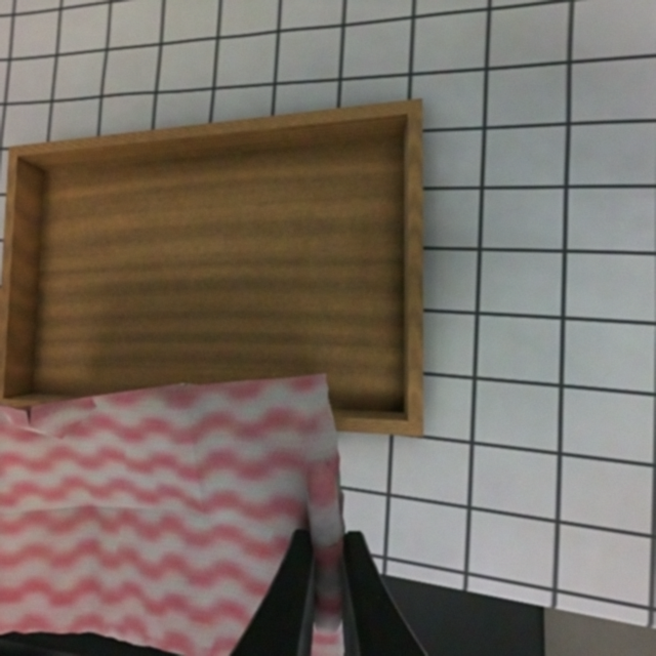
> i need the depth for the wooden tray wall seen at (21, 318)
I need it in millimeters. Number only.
200
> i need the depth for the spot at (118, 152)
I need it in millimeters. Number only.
192
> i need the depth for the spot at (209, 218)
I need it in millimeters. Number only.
191
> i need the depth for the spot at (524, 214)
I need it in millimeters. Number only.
168
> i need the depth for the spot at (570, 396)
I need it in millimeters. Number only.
160
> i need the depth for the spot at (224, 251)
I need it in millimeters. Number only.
189
